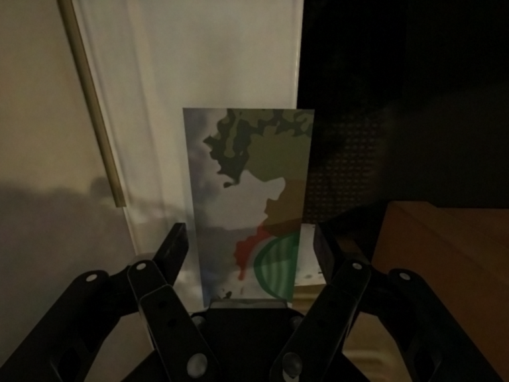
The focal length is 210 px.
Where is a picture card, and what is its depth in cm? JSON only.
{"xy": [266, 166], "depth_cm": 13.5}
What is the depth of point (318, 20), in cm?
60.4
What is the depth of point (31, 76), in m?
0.096
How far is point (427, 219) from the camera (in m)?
0.660
